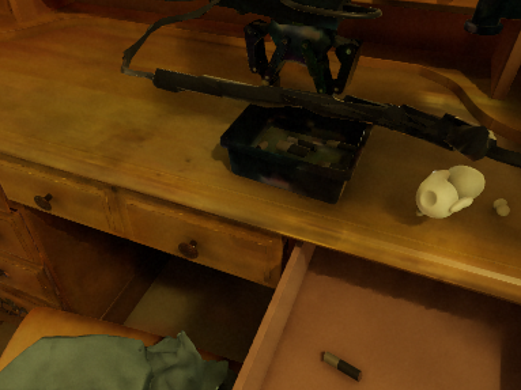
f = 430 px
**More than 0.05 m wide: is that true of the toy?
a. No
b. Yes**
b

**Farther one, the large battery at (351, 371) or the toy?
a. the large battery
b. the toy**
a

